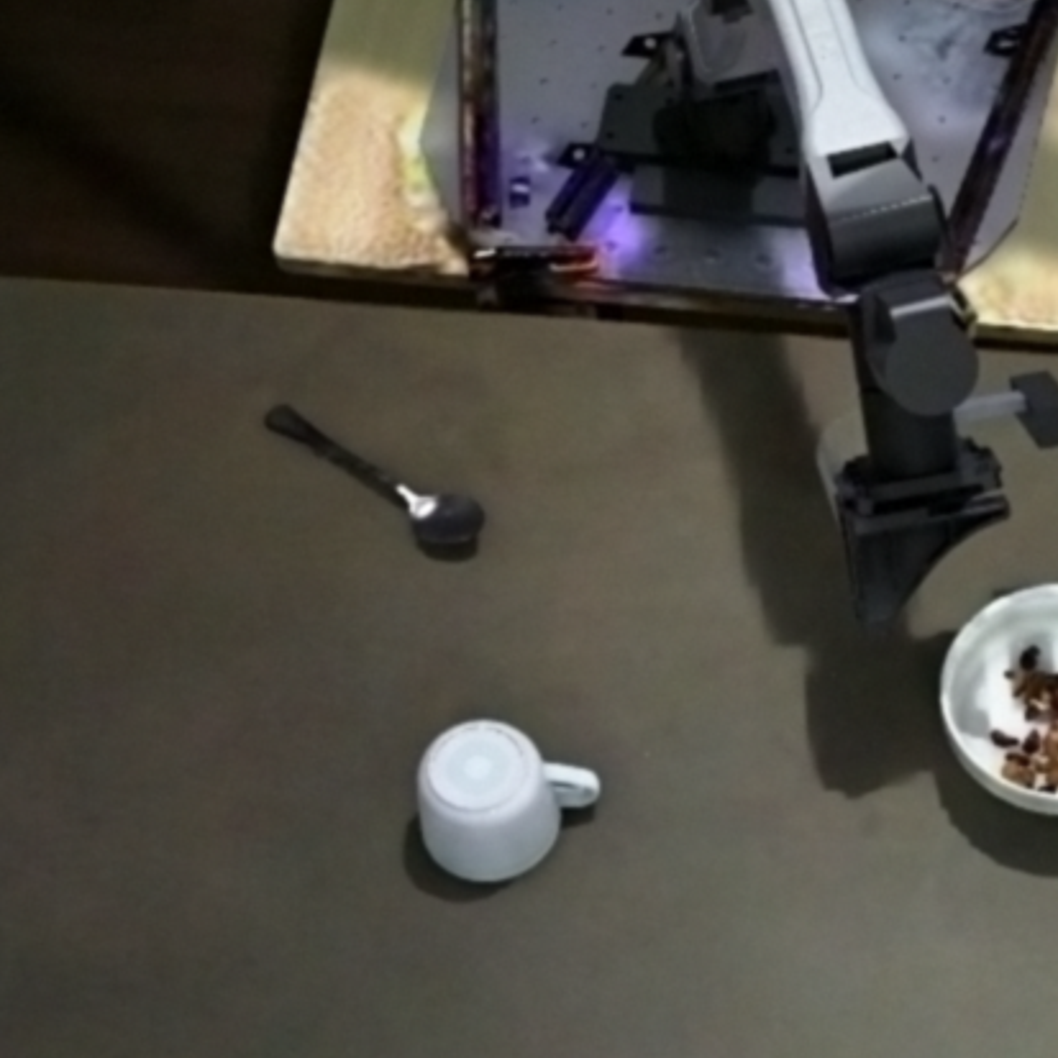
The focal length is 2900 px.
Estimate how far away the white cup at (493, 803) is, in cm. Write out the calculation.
Real span ≈ 10.3 cm
Edges: (454, 873), (530, 741)
Span in the image = √((530 - 454)² + (873 - 741)²) = 152 px
Depth = focal length × real span / span in the image = 2900 × 10.3 / 152 = 196.5 cm
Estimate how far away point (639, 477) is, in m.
2.055
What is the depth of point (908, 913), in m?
1.880
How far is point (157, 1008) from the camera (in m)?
1.834
